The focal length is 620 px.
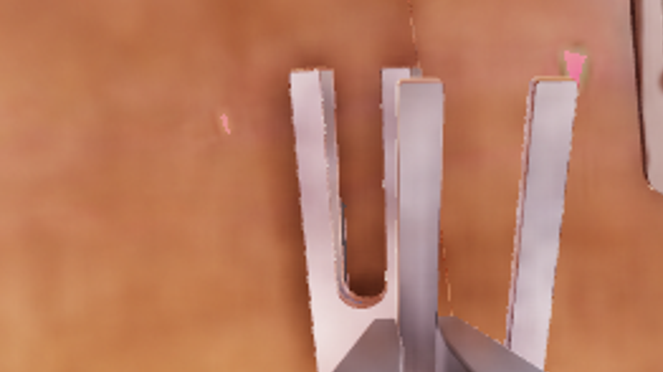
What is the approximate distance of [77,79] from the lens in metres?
0.143

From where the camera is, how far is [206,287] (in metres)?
0.159

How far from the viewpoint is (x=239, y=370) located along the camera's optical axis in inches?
6.55

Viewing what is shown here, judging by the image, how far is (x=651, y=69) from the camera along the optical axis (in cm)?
14.2

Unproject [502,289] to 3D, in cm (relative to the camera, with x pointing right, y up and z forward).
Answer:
(4.6, -2.8, 15.8)

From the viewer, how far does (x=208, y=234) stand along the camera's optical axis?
155mm

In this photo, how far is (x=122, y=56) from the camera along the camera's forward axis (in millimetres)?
142

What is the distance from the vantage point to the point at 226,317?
0.162 m

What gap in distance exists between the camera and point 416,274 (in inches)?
3.85

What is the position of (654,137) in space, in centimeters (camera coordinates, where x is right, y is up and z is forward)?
(8.0, 1.2, 14.7)

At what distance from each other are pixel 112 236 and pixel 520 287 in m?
0.100

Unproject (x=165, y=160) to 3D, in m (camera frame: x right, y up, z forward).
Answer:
(-0.037, 0.005, 0.150)

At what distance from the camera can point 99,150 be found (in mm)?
149

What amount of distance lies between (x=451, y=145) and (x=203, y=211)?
0.201ft
